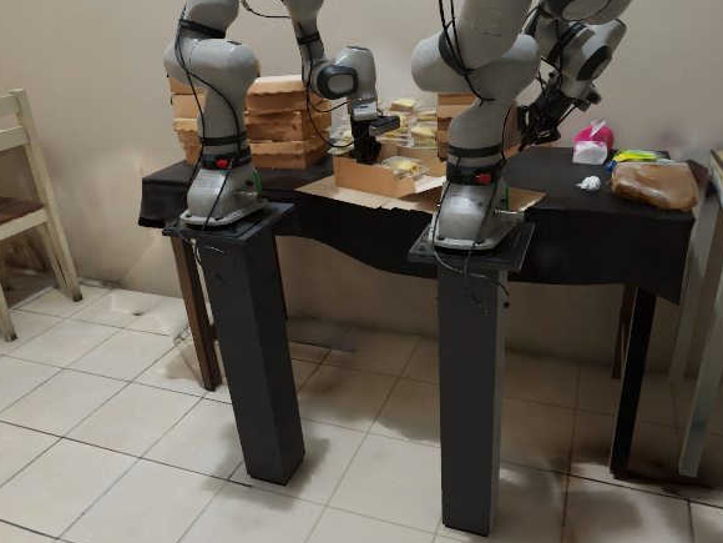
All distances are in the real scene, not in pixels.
measured distance point [481, 131] to point [277, 252] ... 155 cm
point [277, 252] observed depth ... 257 cm
camera depth of point [567, 142] ... 197 cm
point [393, 481] distance from lens ... 178 cm
point [390, 81] → point [567, 142] length ... 66 cm
